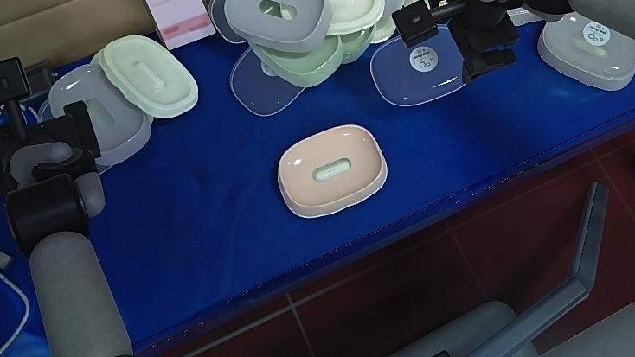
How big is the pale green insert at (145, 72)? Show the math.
Physical span ≈ 13.9 cm
Edges: (113, 40), (185, 112)
Span in pixels = √((185 − 113)² + (112 − 40)²) = 102 px
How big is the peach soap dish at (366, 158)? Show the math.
Physical span ≈ 13.5 cm
Edges: (281, 190), (380, 149)
Span in pixels = √((380 − 281)² + (190 − 149)²) = 107 px
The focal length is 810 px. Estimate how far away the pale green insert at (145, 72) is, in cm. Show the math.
Depth = focal length × physical span / span in pixels = 810 × 13.9 / 102 = 110.4 cm
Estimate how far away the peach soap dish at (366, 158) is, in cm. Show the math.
Depth = focal length × physical span / span in pixels = 810 × 13.5 / 107 = 102.2 cm
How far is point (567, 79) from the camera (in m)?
1.10
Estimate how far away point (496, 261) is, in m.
1.58
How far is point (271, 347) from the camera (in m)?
1.51
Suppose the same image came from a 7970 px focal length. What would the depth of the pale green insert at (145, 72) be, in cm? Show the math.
Depth = focal length × physical span / span in pixels = 7970 × 13.9 / 102 = 1086.1 cm
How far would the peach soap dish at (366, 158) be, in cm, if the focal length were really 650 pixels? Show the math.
Depth = focal length × physical span / span in pixels = 650 × 13.5 / 107 = 82.0 cm
